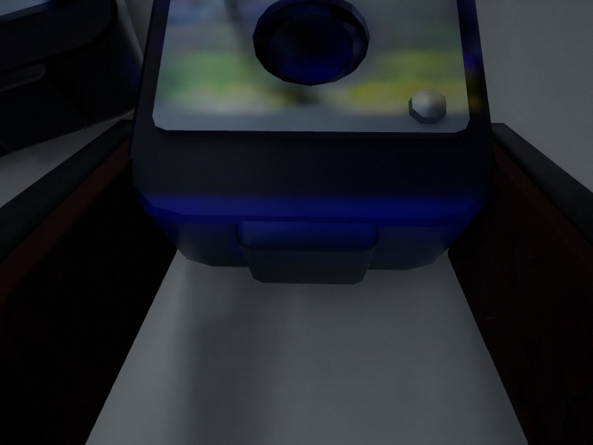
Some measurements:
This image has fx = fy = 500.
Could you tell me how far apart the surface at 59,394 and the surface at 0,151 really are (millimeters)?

about 77 mm

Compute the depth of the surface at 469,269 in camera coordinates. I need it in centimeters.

about 6.9 cm

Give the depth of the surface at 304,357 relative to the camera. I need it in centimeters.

about 9.2 cm

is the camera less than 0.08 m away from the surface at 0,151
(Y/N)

N

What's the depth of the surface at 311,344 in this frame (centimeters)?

about 9.2 cm

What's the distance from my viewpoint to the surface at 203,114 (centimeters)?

about 6.2 cm

